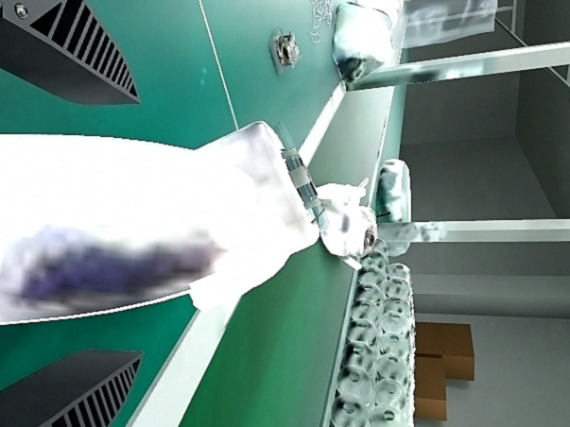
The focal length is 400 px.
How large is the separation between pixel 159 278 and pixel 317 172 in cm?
60.8

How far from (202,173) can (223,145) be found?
0.100 feet

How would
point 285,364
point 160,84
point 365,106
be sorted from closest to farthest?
point 160,84, point 285,364, point 365,106

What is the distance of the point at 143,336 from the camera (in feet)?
0.960

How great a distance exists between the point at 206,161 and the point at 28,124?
0.127 m

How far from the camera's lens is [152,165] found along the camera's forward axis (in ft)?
0.465

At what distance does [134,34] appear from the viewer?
292 millimetres

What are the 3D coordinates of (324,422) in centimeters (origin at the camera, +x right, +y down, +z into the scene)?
(7.2, 37.0, 70.6)

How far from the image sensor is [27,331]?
214 mm

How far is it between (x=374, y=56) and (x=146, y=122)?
0.704 meters

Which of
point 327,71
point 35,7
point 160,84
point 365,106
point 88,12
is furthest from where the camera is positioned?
point 365,106

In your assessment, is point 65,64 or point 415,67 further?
point 415,67

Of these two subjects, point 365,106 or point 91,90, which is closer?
point 91,90

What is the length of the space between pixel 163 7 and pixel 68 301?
0.884 ft

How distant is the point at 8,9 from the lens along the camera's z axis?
0.330 feet

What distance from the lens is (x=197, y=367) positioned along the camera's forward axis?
0.344 metres

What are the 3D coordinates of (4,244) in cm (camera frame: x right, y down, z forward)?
(-9.3, 1.0, 14.0)

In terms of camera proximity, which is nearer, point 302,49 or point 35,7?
point 35,7

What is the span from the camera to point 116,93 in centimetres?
14.8

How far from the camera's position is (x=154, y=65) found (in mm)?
311

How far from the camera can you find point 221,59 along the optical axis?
409mm

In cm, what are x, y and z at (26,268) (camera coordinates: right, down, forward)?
(-8.6, 1.8, 13.9)

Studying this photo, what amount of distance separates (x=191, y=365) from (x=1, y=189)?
9.42 inches
